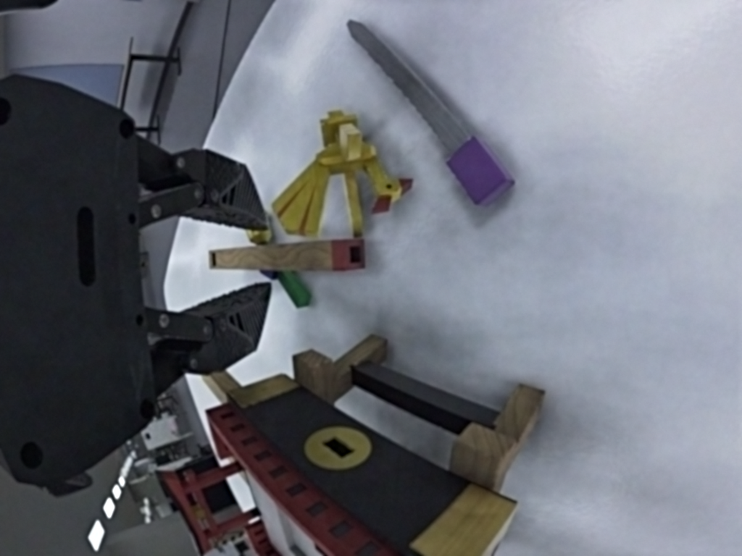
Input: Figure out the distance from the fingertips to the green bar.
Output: 0.027 m.
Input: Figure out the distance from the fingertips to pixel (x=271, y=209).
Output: 0.055 m.
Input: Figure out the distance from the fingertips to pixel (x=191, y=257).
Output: 0.292 m.
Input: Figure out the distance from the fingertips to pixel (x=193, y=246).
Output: 0.278 m.
